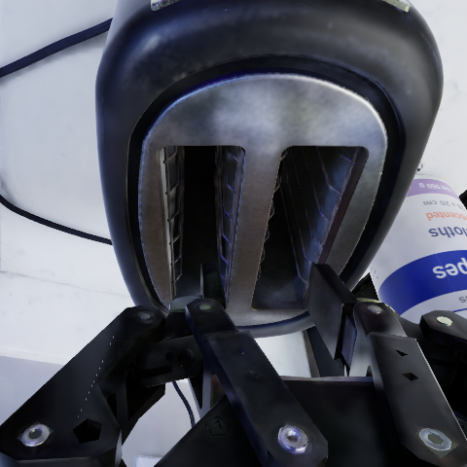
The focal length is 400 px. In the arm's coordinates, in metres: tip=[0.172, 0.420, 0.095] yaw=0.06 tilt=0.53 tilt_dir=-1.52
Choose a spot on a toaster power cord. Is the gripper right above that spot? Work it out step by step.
Toaster power cord: pixel (89, 35)
Where the gripper would land: (254, 219)
Error right in the image ≈ -0.112 m
Error up in the image ≈ 0.013 m
Image right, in the arm's axes = (cos(yaw), sin(yaw)) = (cos(0.06), sin(0.06)) = (0.998, 0.060)
Image up, in the arm's axes = (-sin(yaw), cos(yaw)) = (-0.060, 0.998)
Move = error right × image right + error up × image up = -0.112 × (0.998, 0.060) + 0.013 × (-0.060, 0.998) = (-0.113, 0.006) m
Target = tip + move = (0.172, 0.420) + (-0.113, 0.006) = (0.059, 0.426) m
Distance to move = √((-0.113)² + 0.006²) = 0.113 m
Lined up (within 0.02 m)? 0.113 ≥ 0.02, so no
